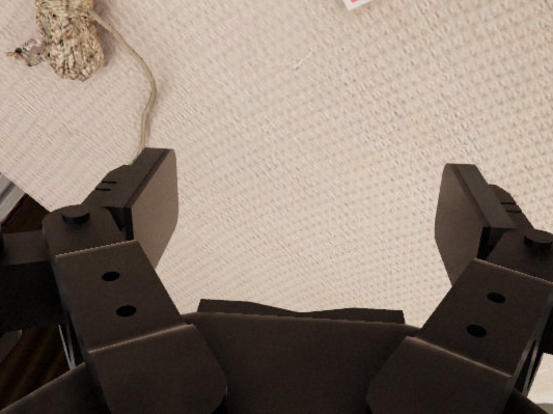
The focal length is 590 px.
**Question:** how far left-right is the beige cord relative to the hand
Give it in mm.
**Answer:** Left: 162 mm.

**Question:** In which direction and by how much should the end effector translate sideways to align with point (389,71) in mm?
**Answer:** Right: 55 mm.

**Question:** Please say if point (534,132) is on the left or right of the tool.
**Answer:** Right.

**Question:** From the jaws, how far left or right is point (364,170) in mm?
**Answer:** Right: 44 mm.

**Question:** What's the camera depth reading for the beige cord in mm?
**Answer:** 435 mm.

